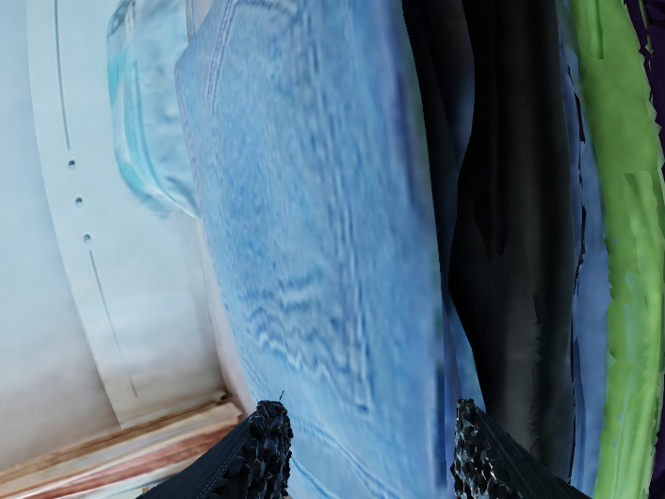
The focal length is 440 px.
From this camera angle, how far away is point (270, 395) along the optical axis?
23.6 centimetres

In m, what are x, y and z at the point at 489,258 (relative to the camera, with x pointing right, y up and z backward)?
(0.041, -0.002, -0.110)

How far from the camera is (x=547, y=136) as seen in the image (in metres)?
0.097

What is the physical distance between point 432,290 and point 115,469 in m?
1.470

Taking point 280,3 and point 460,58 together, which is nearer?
point 460,58

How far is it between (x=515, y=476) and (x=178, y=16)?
1.138m

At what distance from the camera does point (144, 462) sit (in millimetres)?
1238

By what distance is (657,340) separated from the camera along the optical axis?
11.2cm

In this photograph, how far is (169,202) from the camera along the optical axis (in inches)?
49.94

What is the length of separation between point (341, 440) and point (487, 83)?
0.133m

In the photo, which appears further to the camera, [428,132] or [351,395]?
[351,395]

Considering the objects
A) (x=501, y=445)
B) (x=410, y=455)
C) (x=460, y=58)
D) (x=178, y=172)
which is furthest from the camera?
(x=178, y=172)

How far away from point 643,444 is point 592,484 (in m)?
0.028

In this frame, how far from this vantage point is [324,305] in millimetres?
140

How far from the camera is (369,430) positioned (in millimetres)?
134

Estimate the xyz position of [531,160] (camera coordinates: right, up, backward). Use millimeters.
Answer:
(48, 22, -99)

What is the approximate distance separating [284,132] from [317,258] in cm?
4.2

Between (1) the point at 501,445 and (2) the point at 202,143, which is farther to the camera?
(2) the point at 202,143

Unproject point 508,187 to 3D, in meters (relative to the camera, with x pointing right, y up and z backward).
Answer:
(0.043, 0.016, -0.103)

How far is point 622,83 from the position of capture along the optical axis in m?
0.111

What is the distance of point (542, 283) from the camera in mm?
105

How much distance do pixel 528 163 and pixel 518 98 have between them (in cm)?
1.6

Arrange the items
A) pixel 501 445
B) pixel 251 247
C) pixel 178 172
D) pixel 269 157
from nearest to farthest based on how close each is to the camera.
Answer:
pixel 501 445
pixel 269 157
pixel 251 247
pixel 178 172
